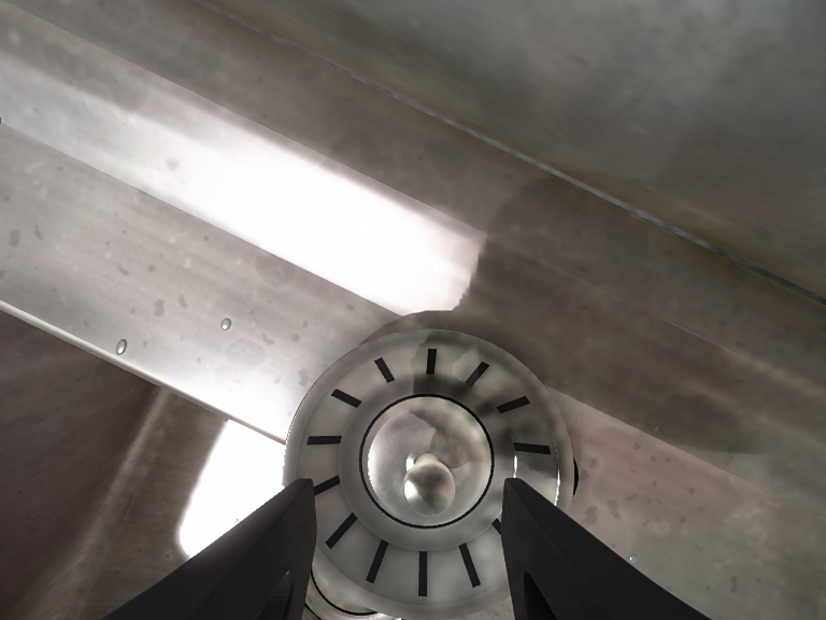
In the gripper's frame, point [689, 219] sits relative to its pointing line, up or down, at 5.3 centimeters up.
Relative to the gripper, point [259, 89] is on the left.
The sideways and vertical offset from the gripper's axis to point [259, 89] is 4.1 centimeters to the left and 8.7 centimeters up.
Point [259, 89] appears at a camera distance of 10.1 centimeters.
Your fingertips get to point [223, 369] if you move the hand 5.6 centimeters to the left, 0.9 centimeters up and 4.3 centimeters forward.
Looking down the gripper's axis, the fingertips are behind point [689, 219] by 3.6 centimeters.
